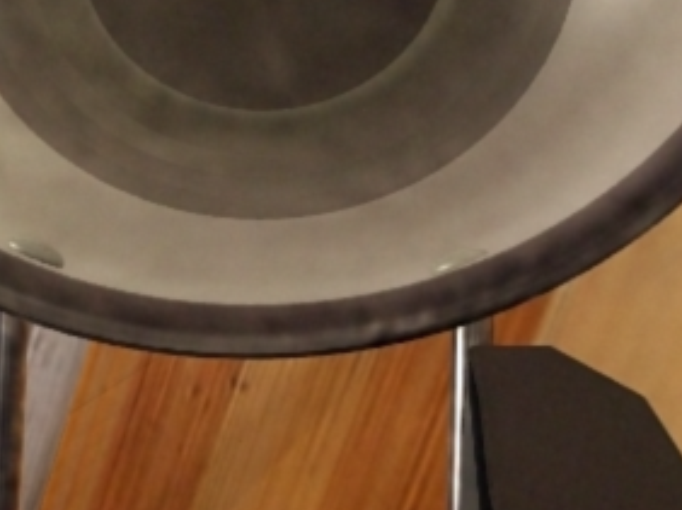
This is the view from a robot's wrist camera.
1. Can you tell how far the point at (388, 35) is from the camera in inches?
About 6.4 inches
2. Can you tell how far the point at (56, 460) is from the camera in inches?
About 14.3 inches
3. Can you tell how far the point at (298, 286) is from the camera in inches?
About 5.6 inches
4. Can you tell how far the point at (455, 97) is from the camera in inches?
About 6.3 inches
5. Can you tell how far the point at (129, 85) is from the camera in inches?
About 6.3 inches
